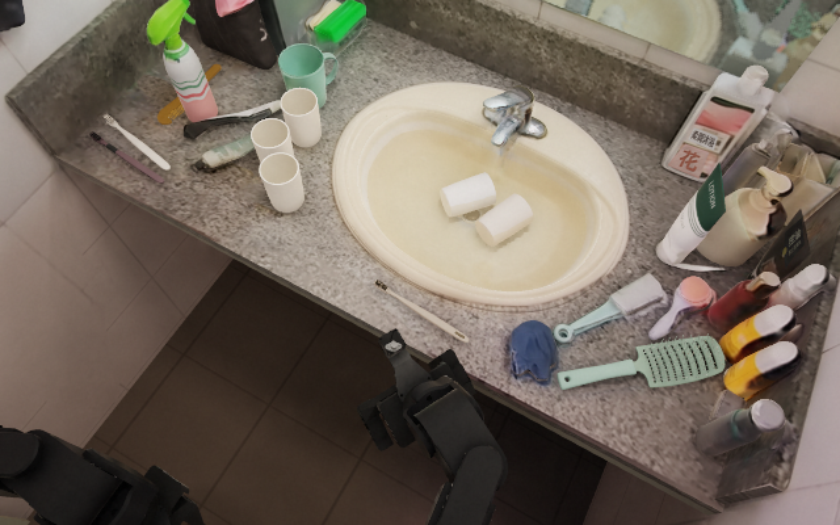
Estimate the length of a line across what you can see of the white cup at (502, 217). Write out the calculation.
Real span ≈ 9.4 cm
Endpoints: (485, 229), (526, 202)
Span in the image = √((526 − 485)² + (229 − 202)²) = 49 px
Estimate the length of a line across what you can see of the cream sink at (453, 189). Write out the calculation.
Real span ≈ 53.0 cm
Endpoints: (338, 152), (621, 243)
Span in the image = √((621 − 338)² + (243 − 152)²) = 297 px
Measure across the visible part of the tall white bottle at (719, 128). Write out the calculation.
Real span ≈ 9.4 cm
Endpoints: (695, 113), (742, 143)
Span in the image = √((742 − 695)² + (143 − 113)²) = 56 px
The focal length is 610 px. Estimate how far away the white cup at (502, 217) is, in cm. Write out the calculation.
Distance = focal length × real span ÷ span in the image = 610 × 9.4 ÷ 49 = 117.0 cm
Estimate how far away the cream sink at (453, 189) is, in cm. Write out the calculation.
Distance = focal length × real span ÷ span in the image = 610 × 53.0 ÷ 297 = 108.9 cm
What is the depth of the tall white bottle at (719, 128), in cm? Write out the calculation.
Distance = focal length × real span ÷ span in the image = 610 × 9.4 ÷ 56 = 102.4 cm
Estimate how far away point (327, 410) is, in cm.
171.0
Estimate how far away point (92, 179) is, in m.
1.105
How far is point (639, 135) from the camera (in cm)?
117.3
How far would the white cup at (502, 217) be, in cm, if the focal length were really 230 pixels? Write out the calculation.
Distance = focal length × real span ÷ span in the image = 230 × 9.4 ÷ 49 = 44.1 cm
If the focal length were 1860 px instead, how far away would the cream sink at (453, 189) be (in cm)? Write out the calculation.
Distance = focal length × real span ÷ span in the image = 1860 × 53.0 ÷ 297 = 331.9 cm
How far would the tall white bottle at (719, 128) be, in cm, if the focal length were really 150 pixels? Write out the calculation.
Distance = focal length × real span ÷ span in the image = 150 × 9.4 ÷ 56 = 25.2 cm
